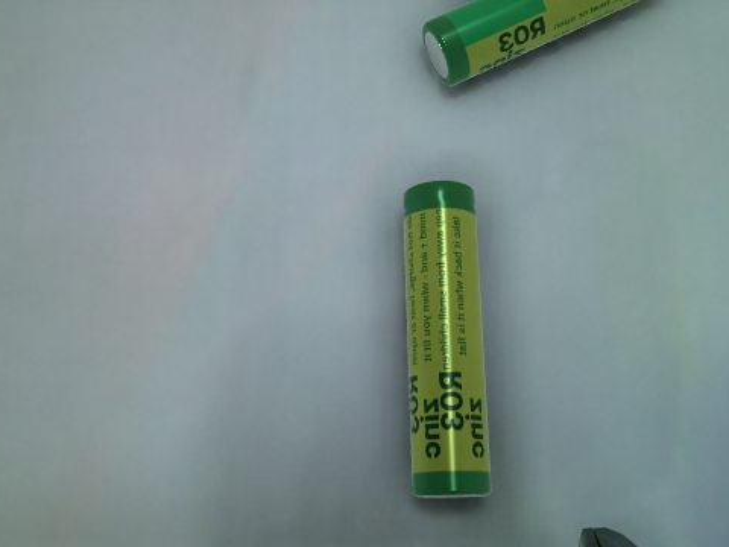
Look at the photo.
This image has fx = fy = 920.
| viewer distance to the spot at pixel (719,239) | 13.6 cm |
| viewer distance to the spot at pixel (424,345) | 12.2 cm |
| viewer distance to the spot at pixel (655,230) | 13.6 cm |
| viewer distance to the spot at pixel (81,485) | 12.6 cm |
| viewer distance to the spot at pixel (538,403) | 12.9 cm |
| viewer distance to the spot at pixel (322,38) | 14.5 cm |
